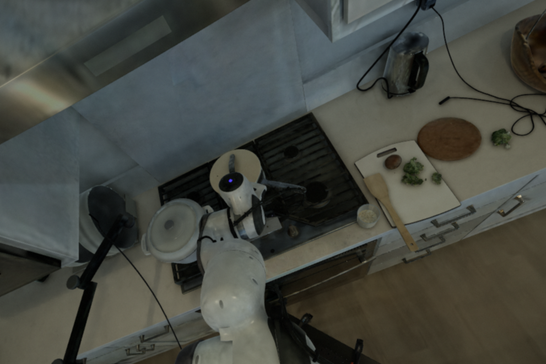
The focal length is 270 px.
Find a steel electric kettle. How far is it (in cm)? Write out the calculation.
Position in the image: (409, 74)
Endpoints: (387, 58), (428, 68)
Size in the image = √((428 − 387)² + (68 − 58)²) = 42 px
True size ≈ 14.9 cm
Depth = focal length × true size ÷ size in the image = 270 × 14.9 ÷ 42 = 95.8 cm
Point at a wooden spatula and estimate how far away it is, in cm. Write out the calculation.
Position in the image: (373, 183)
Endpoints: (370, 175), (414, 251)
Size in the image = √((414 − 370)² + (251 − 175)²) = 88 px
True size ≈ 29.6 cm
Depth = focal length × true size ÷ size in the image = 270 × 29.6 ÷ 88 = 90.8 cm
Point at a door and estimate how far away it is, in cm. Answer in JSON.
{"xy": [542, 197], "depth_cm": 127.6}
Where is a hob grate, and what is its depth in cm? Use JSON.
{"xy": [180, 177], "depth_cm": 125.8}
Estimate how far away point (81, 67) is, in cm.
33.9
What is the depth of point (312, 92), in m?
1.140
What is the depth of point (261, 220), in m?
0.700
